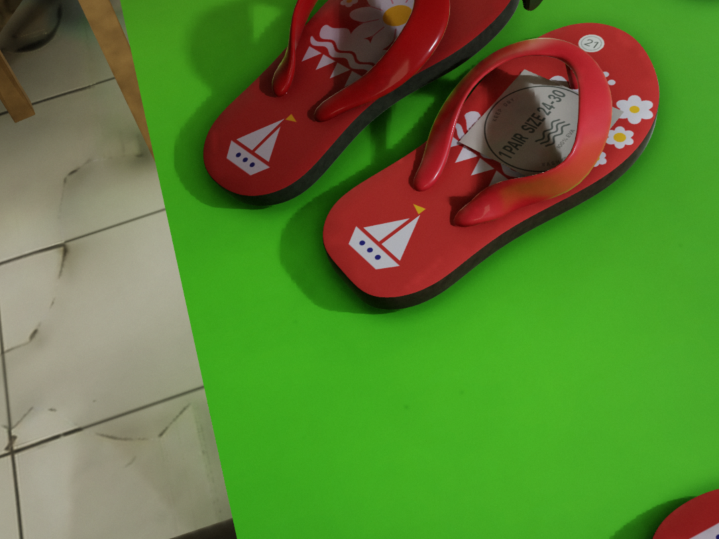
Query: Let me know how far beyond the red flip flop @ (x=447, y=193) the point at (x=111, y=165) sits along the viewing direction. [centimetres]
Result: 106.1
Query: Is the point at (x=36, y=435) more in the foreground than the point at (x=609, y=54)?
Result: no
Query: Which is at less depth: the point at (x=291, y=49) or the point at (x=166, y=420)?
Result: point at (x=291, y=49)
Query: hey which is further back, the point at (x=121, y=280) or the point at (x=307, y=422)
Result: point at (x=121, y=280)
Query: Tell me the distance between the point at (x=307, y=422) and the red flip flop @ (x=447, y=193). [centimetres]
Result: 10.9
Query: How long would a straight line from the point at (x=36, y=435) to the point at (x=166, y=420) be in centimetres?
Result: 16.8
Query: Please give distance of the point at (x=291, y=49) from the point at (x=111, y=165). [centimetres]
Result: 108.3
